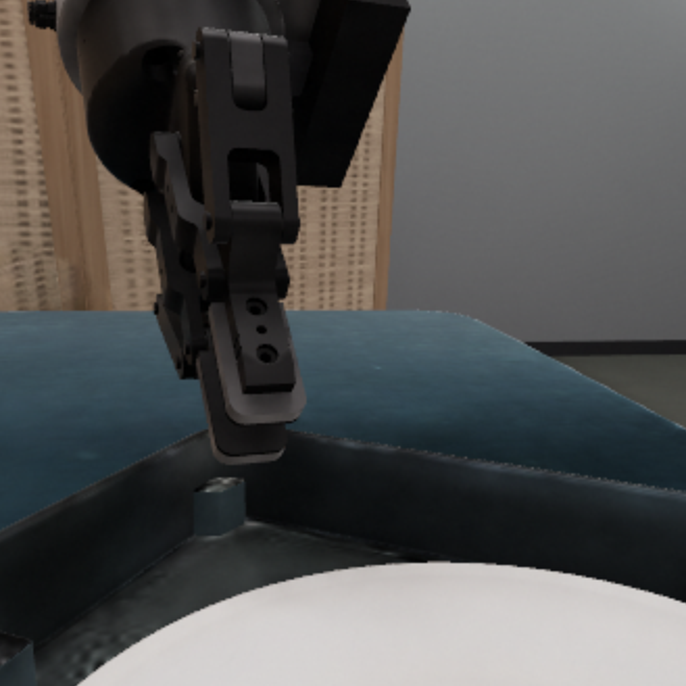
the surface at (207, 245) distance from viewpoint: 23 centimetres.
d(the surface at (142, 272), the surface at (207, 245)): 79 centimetres.
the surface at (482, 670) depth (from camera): 20 centimetres.
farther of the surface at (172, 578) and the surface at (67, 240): The surface at (67, 240).
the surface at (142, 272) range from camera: 99 centimetres.
